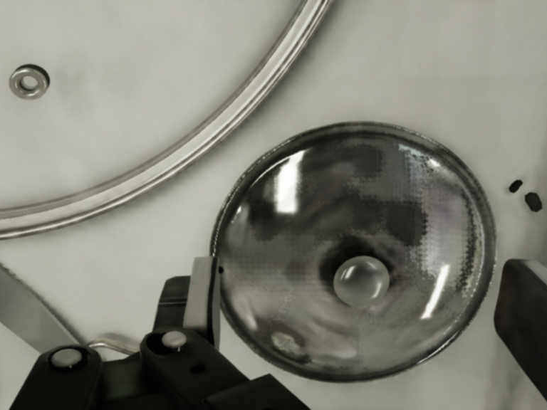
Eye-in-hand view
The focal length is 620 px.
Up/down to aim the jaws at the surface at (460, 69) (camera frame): Up.
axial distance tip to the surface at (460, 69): 3 cm.
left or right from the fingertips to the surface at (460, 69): Right.
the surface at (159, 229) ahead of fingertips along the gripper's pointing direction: 3 cm.
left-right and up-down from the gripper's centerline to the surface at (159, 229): Left: 6 cm, then up: 0 cm.
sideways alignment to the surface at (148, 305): Left: 6 cm.
